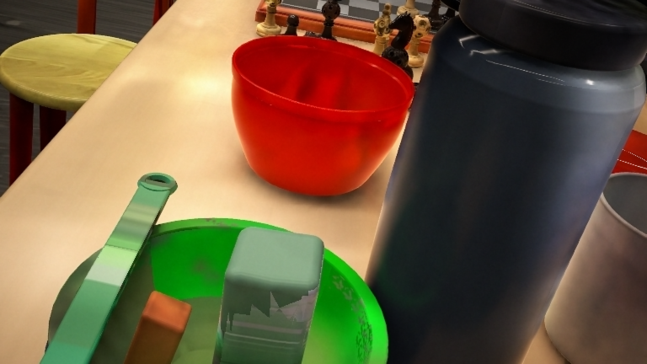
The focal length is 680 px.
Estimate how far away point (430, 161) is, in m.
0.28
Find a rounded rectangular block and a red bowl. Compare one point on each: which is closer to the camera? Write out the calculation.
Rounded rectangular block: at (280, 275), depth ~ 24.6 cm
Red bowl: at (318, 131), depth ~ 45.6 cm
Compare the depths: 24.6 < 45.6
Closer: rounded rectangular block
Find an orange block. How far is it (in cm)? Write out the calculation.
Pixel: (162, 325)
Edges: (137, 326), (179, 342)
Span in the image = sqrt((179 - 137)**2 + (342 - 326)**2) = 45 px
Physical span ~ 1.8 cm
Depth = focal length * physical span / span in the image = 680 * 1.8 / 45 = 27.2 cm
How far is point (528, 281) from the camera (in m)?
0.29
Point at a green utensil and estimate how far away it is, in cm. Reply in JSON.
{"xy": [96, 295], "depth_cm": 28.0}
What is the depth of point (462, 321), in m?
0.30
